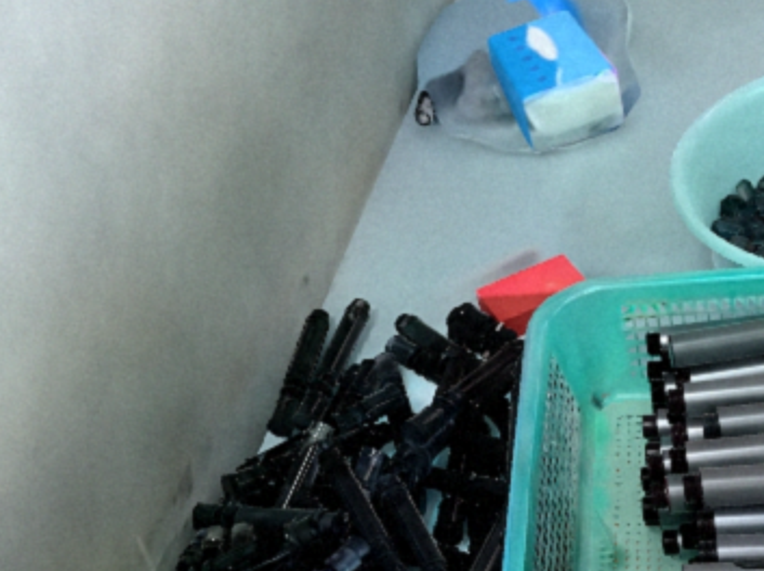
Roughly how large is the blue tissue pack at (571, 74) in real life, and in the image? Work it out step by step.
Actual size ≈ 10.8 cm
Opposite edges: (506, 97), (610, 61)
Apparent size = √((610 - 506)² + (97 - 61)²) = 110 px
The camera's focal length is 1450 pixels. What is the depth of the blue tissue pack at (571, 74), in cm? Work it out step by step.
Distance = focal length · actual size / apparent size = 1450 · 10.8 / 110 = 142.4 cm
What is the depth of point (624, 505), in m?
1.100
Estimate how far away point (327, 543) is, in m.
1.085
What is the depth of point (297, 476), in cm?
114.8
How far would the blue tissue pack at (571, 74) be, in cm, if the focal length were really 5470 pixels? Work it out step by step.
Distance = focal length · actual size / apparent size = 5470 · 10.8 / 110 = 537.1 cm
